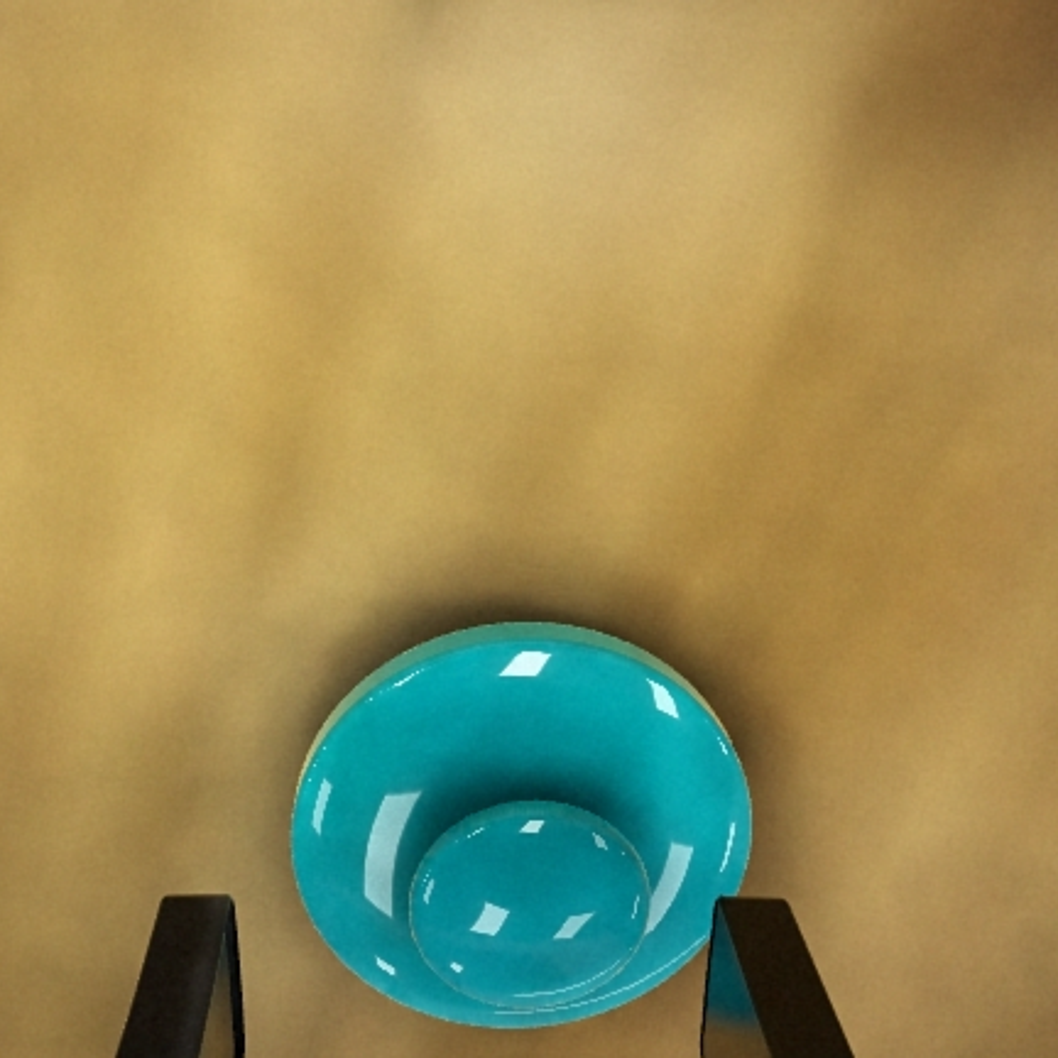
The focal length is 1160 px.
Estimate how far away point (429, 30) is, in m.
0.117
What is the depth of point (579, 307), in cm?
12.7
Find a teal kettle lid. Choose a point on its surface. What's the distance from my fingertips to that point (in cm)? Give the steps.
Where the fingertips would meet: at (468, 957), depth ≈ 12.2 cm
Teal kettle lid: at (530, 880), depth ≈ 12.6 cm
Forward = object depth - fingertip depth = 12.6 - 12.2 = 0.4 cm
Right of the fingertips ≈ 0.7 cm
Down from the fingertips ≈ -0.7 cm
Straight-line distance = √(forward² + right² + down²) = √(0.4² + 0.7² + (-0.7)²) = 1.1 cm
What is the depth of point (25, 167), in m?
0.122
